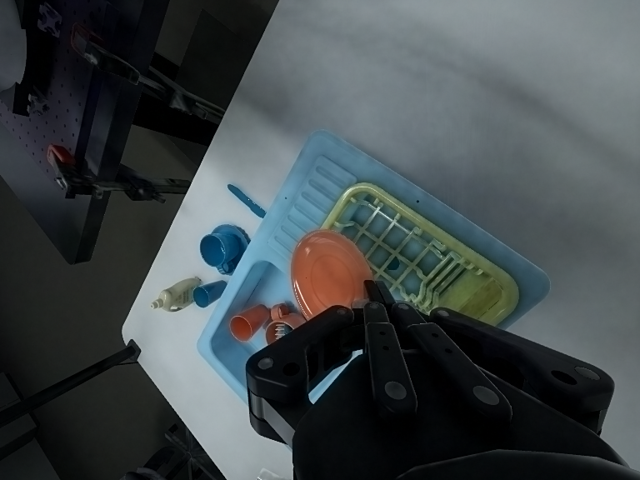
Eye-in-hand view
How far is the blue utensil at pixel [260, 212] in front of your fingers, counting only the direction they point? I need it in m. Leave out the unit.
0.231
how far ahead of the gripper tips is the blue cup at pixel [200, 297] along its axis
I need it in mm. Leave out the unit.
223
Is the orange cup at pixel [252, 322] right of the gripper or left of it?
left
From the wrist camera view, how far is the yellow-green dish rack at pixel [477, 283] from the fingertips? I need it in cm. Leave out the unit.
11.2
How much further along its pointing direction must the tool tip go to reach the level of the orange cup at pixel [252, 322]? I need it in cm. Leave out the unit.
13.1
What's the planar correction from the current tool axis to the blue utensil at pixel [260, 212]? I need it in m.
0.155 to the left; 0.037 up
